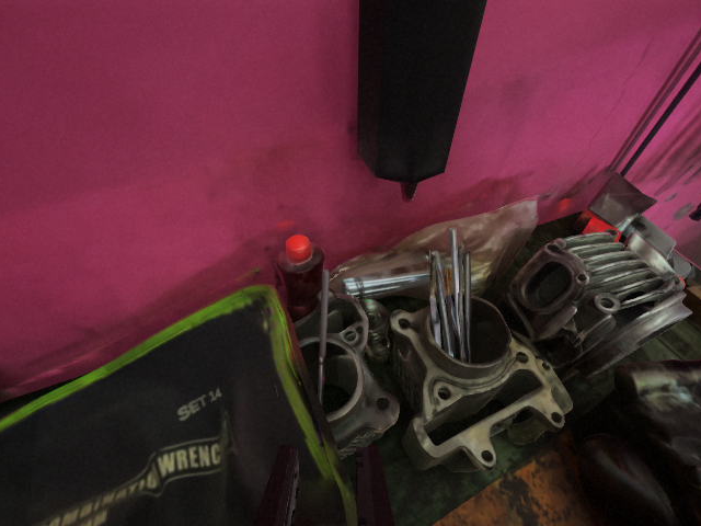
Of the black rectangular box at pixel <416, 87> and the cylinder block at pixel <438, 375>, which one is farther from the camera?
cylinder block

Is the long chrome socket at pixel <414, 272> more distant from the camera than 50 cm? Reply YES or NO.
NO

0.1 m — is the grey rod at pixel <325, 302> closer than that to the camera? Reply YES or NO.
NO

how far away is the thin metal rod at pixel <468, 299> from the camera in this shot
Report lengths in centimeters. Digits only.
27.6

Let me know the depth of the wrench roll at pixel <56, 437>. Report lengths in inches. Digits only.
10.2

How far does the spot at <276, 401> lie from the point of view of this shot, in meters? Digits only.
0.228

